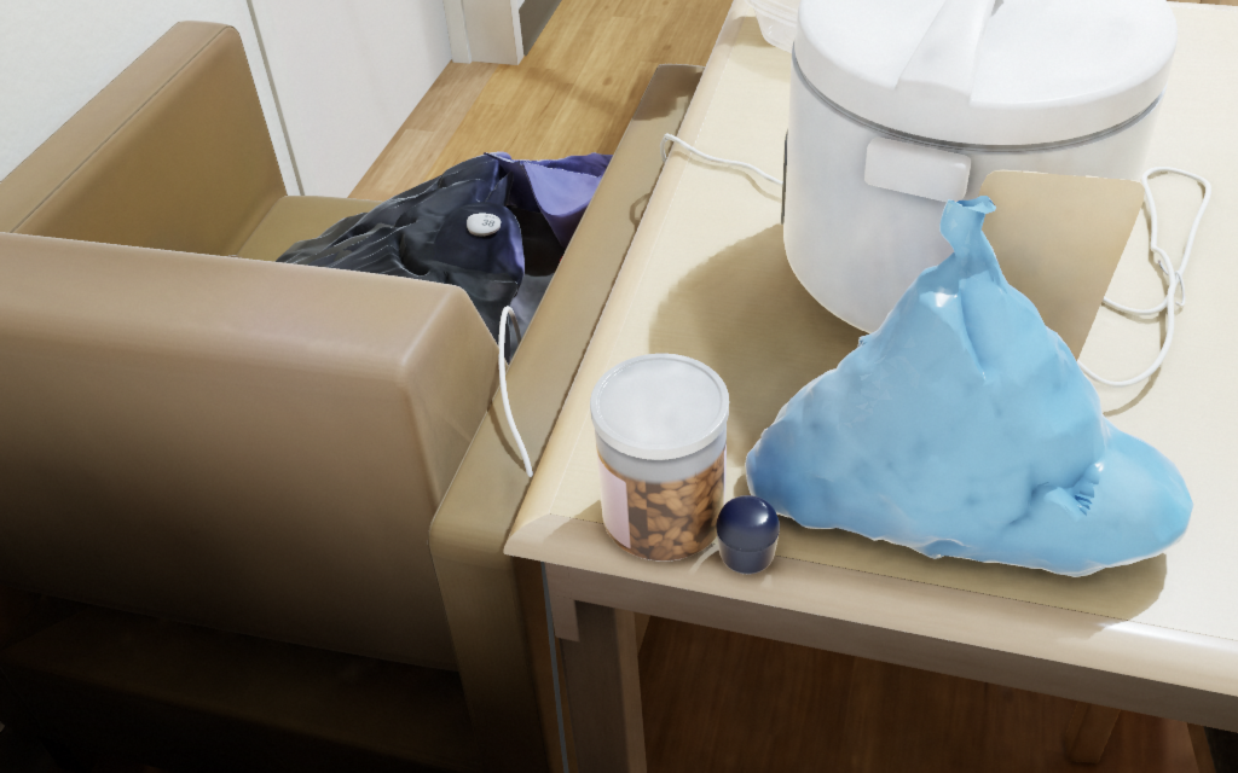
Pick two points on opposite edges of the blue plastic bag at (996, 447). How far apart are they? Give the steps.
Actual size: about 21.9 cm
Edges: (859, 337), (1138, 560)
Size in the image = sqrt((1138 - 859)^2 + (560 - 337)^2) = 357 px
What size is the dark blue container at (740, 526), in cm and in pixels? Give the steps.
Actual size: about 5.2 cm
Edges: (747, 495), (747, 573)
Size in the image = 573 - 495 = 78 px
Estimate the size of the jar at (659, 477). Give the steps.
Actual size: about 13.9 cm
Edges: (659, 354), (659, 561)
Size in the image = 561 - 354 = 207 px
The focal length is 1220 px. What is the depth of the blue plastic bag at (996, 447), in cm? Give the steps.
Distance = focal length * actual size / size in the image = 1220 * 21.9 / 357 = 74.8 cm
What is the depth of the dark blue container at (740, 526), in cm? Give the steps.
Distance = focal length * actual size / size in the image = 1220 * 5.2 / 78 = 81.3 cm
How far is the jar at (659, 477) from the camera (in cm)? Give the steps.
Distance = focal length * actual size / size in the image = 1220 * 13.9 / 207 = 81.9 cm
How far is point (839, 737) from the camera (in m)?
1.58
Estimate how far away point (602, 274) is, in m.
1.18
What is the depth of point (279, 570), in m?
1.11
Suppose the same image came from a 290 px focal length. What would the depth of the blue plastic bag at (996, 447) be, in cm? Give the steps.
Distance = focal length * actual size / size in the image = 290 * 21.9 / 357 = 17.8 cm
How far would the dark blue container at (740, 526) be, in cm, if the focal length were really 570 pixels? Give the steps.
Distance = focal length * actual size / size in the image = 570 * 5.2 / 78 = 38.0 cm
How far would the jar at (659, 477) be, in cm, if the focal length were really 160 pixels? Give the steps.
Distance = focal length * actual size / size in the image = 160 * 13.9 / 207 = 10.7 cm
